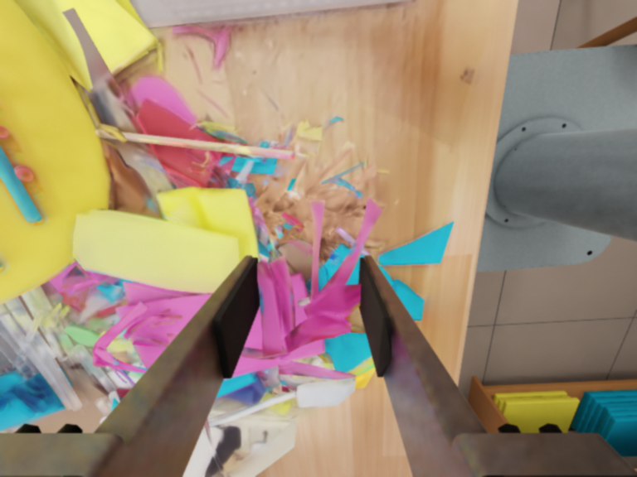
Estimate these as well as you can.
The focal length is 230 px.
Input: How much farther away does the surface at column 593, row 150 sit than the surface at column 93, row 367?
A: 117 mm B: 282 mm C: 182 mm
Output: A: 117 mm
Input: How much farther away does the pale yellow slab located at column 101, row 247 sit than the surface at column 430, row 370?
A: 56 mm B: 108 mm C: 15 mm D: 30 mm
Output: B: 108 mm
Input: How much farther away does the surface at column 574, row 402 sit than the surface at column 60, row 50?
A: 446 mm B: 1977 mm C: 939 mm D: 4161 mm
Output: C: 939 mm
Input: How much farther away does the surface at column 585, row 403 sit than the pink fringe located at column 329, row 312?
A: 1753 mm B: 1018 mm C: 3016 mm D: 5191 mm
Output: B: 1018 mm
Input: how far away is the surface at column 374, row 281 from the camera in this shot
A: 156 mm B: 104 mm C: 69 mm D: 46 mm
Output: B: 104 mm
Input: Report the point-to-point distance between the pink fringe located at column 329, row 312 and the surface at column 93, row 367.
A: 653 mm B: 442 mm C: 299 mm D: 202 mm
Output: C: 299 mm
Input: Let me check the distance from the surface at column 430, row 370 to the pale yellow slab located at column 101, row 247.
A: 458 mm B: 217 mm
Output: B: 217 mm
